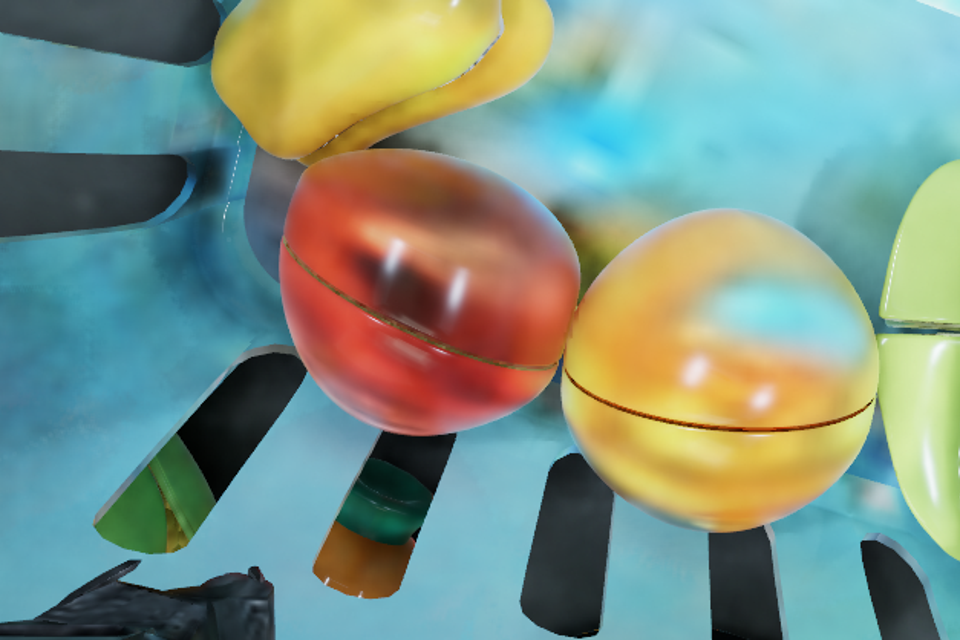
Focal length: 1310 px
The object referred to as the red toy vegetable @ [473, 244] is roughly 52 mm long.
